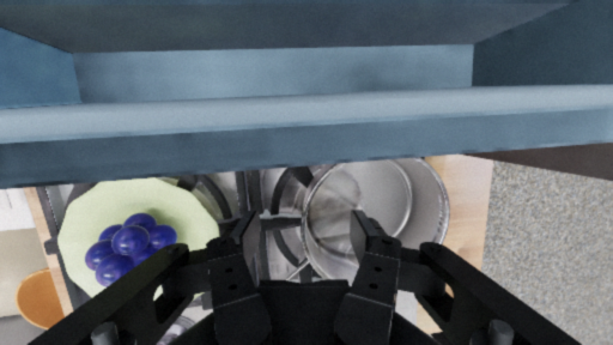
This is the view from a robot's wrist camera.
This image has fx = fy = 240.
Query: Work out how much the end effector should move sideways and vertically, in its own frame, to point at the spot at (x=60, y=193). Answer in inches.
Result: 6.8 in left, 0.6 in up
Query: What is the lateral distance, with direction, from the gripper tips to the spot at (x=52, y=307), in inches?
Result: 11.2 in left
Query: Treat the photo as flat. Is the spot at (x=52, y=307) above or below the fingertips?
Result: Below
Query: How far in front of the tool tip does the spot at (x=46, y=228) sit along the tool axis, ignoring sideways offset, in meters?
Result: ~0.032 m
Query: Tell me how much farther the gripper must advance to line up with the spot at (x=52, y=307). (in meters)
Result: ~0.090 m
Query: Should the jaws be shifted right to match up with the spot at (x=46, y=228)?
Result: No
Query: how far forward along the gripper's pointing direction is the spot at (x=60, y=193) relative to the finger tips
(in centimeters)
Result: ~2.2 cm
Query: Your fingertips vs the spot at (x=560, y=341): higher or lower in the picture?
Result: Higher
